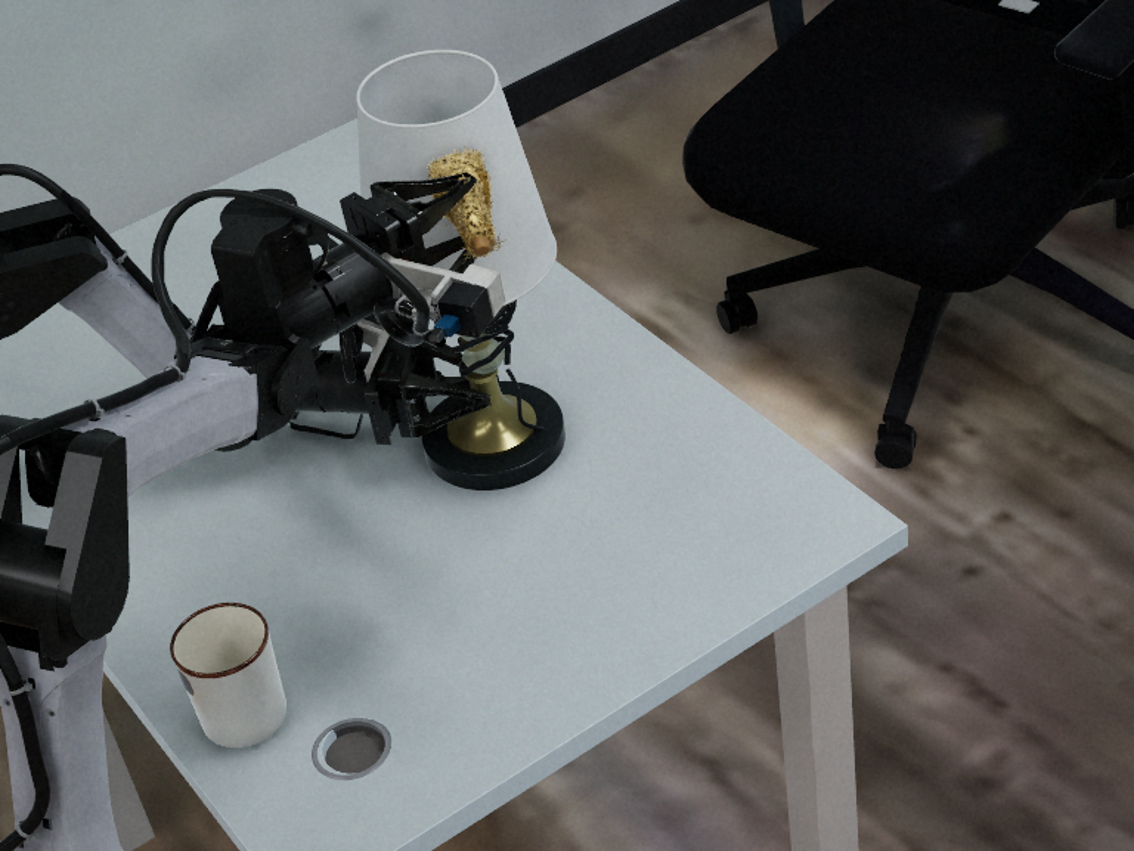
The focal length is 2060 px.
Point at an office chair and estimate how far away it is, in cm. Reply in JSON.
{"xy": [907, 139], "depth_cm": 279.6}
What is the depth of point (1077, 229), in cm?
330.3
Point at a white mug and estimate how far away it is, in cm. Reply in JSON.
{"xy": [208, 656], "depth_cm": 166.8}
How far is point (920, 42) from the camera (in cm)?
296.9
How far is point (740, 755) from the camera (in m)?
2.58
